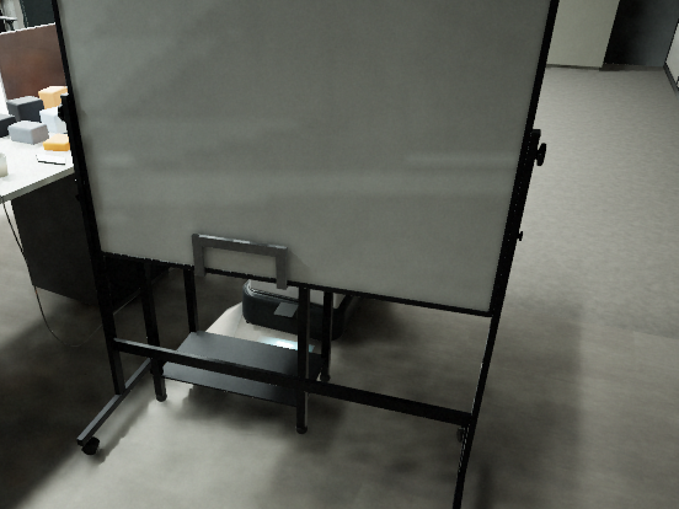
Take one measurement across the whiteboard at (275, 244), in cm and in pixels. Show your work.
Physical span ~ 126.5 cm
Edge pixels: (87, 244), (516, 244)
Span in the image = 516 - 87 = 429 px
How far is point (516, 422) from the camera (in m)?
2.319
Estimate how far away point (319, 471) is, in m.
2.118
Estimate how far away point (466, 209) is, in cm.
155.2
